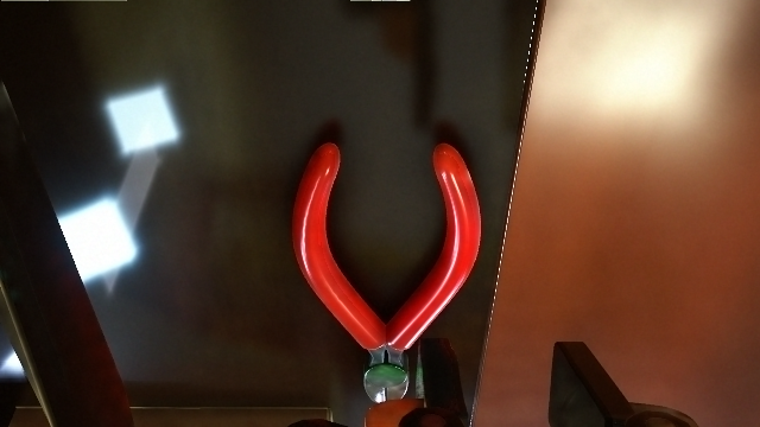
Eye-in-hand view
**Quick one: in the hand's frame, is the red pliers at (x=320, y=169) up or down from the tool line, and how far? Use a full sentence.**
For the arm to point straight at the red pliers at (x=320, y=169), its up/down shift in the gripper's own frame is 47 millimetres up.

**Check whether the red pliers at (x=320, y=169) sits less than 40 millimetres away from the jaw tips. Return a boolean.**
False

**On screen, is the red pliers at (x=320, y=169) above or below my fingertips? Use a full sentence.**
The red pliers at (x=320, y=169) appears above the fingertips in the camera image.

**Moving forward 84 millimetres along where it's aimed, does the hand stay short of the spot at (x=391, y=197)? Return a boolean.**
False

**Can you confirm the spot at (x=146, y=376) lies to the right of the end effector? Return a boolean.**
False

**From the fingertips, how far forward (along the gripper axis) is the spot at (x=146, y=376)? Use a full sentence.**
Ignoring sideways offset, the spot at (x=146, y=376) is ahead of the fingertips along the approach axis by 87 millimetres.

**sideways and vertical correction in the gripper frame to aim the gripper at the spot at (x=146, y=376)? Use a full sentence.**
To center the spot at (x=146, y=376) on the tool axis, the gripper moves 112 millimetres left and 43 millimetres down.

